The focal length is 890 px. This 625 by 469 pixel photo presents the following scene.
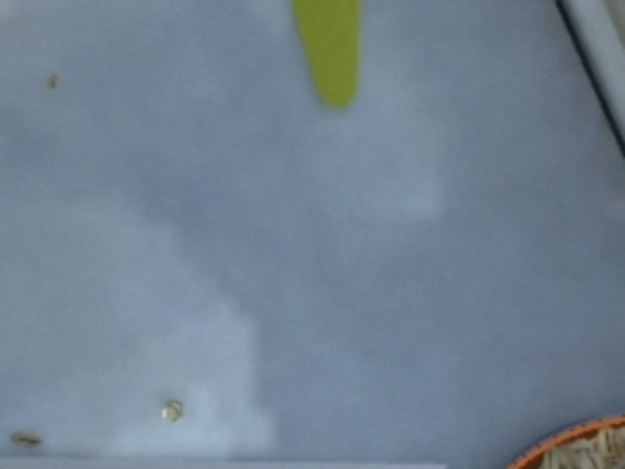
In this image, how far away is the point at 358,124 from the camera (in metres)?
0.28

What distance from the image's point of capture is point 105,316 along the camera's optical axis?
0.29m

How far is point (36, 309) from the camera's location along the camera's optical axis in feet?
0.98

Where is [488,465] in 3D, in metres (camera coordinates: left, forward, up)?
(-0.056, 0.276, -0.073)

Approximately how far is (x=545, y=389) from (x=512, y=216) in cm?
5.6

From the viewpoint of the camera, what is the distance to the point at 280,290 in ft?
0.94

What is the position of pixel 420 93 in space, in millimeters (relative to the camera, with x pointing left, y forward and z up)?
(-34, 280, 44)

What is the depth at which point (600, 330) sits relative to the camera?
0.27 m

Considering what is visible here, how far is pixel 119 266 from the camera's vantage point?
11.56 inches

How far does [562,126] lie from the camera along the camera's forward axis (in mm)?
275

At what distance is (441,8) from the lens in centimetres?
28.0

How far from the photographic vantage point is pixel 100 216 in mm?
295

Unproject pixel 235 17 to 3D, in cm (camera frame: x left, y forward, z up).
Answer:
(2.3, 28.9, 6.8)
